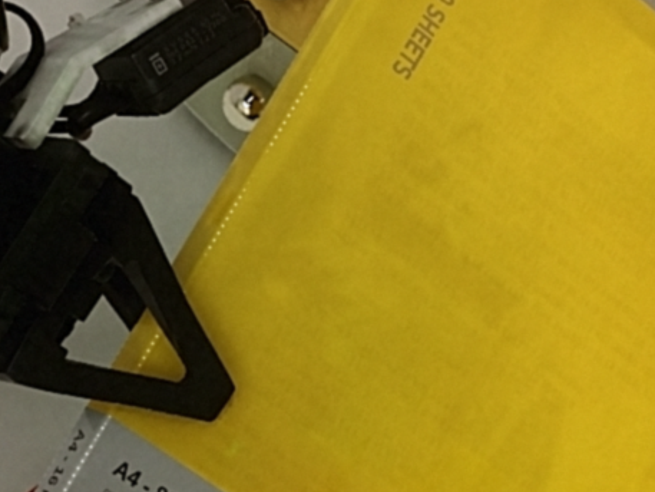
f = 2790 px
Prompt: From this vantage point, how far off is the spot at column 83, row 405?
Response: Around 43.9 inches.

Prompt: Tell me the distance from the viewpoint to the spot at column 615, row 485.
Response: That's 37.6 inches.

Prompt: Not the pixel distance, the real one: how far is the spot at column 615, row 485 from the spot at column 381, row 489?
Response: My estimate is 3.6 inches.

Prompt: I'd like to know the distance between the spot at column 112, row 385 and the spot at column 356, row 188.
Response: Approximately 4.2 inches.

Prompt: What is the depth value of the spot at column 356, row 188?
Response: I'd estimate 35.2 inches.

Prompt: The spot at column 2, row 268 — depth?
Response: Estimated at 31.2 inches.

